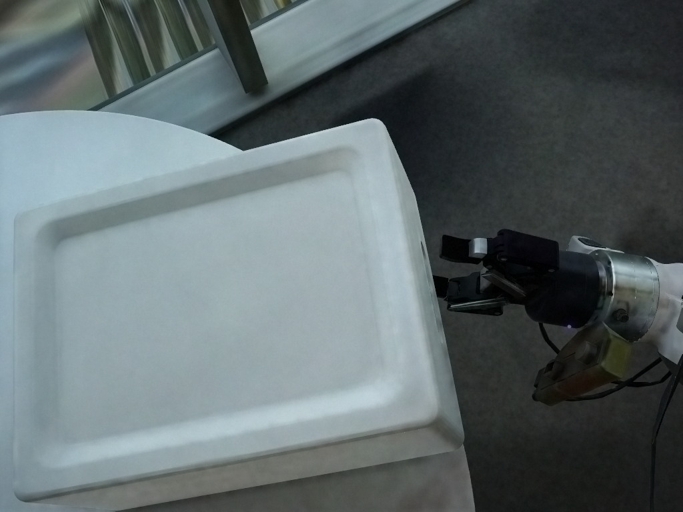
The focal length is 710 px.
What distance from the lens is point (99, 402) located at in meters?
0.602

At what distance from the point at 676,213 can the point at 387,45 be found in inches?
30.44

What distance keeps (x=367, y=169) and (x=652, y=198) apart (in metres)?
1.159

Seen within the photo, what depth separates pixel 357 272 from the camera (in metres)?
0.586

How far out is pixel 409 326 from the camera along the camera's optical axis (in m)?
0.552

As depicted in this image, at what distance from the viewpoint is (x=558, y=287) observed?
66.8 centimetres

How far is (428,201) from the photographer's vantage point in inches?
63.20

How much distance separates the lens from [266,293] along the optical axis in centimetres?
59.9

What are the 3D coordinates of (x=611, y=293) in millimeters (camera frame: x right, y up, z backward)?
(255, -35, -674)

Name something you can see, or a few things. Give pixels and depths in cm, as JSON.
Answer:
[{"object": "white box", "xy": [261, 328], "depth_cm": 59.0}]

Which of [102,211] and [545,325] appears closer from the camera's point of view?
[102,211]

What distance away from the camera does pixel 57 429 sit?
0.602 m

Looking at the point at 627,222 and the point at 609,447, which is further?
the point at 627,222

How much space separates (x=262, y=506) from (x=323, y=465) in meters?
0.123

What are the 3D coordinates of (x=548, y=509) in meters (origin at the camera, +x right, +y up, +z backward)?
(0.396, -0.484, -1.368)

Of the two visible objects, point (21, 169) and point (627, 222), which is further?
point (627, 222)

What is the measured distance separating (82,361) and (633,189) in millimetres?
1305

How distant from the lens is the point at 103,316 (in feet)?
2.054
